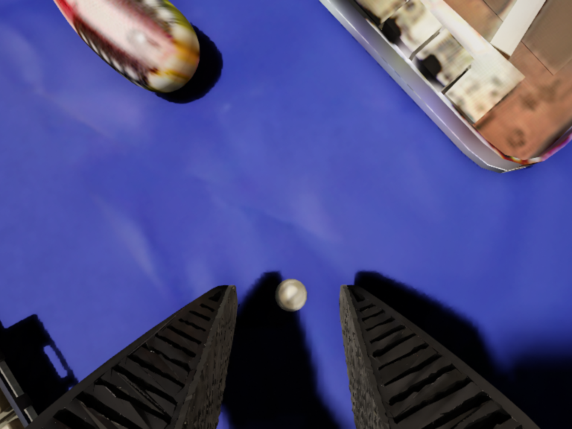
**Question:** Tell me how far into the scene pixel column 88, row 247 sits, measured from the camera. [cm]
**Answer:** 12.5

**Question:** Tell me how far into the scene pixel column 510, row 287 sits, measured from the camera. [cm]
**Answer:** 11.8

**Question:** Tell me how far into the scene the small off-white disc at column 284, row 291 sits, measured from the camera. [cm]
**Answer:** 11.9

